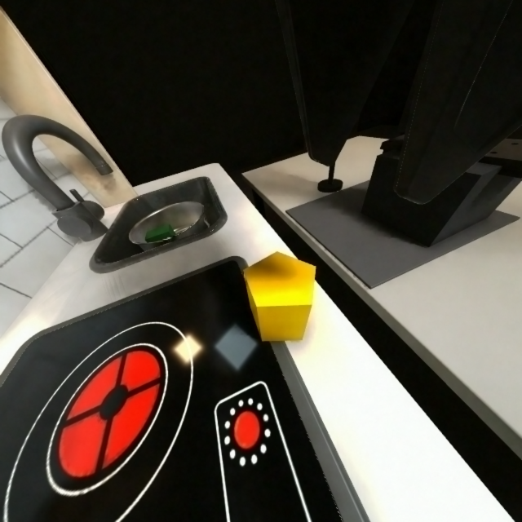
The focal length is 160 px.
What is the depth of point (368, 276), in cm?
25.3
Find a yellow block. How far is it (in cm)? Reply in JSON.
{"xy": [275, 311], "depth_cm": 7.5}
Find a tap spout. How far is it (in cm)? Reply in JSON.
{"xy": [33, 126], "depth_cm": 20.0}
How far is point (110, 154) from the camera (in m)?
1.253
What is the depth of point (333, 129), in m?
0.061
